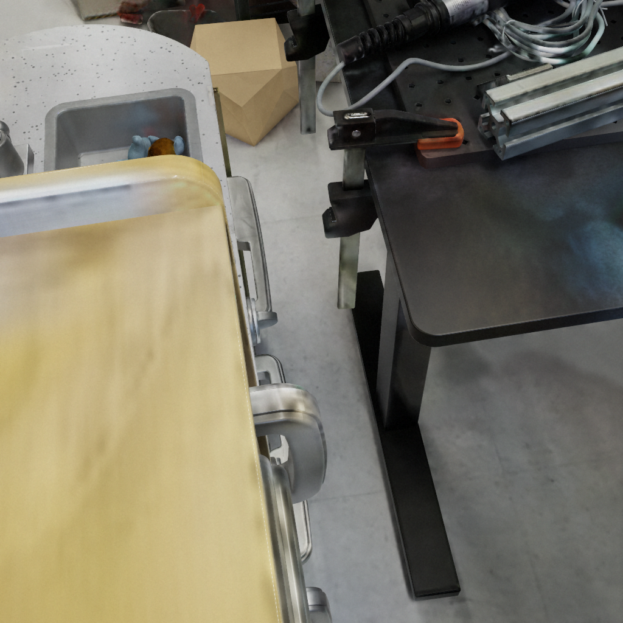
> From where this photo was taken, how far away is the surface at (276, 463) (mm)? Just the number.
731
> From where this photo was taken, how far away is the black cylinder at (404, 27) (mm)? Just the number.
676
> From where this photo was taken, how far away is the surface at (454, 389) (mm)? Just the number.
1373
> From where this photo was taken, how far away is the surface at (583, 583) (mm)? Just the number.
1179
> From where this photo was taken, how far away is the surface at (370, 491) (mm)? Just the number.
1271
> From where this photo was taken, how far away is the surface at (445, 434) (mm)? Just the number.
1325
> Guess how far the surface at (55, 129) is from the lens. Answer in mm. Just the number.
949
